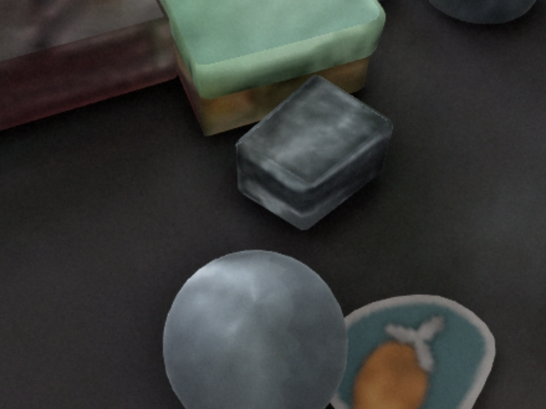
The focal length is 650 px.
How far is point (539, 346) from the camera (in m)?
0.228
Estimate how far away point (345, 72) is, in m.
0.285
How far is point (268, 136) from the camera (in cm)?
24.2
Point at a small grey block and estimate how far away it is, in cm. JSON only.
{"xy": [291, 146], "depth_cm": 24.0}
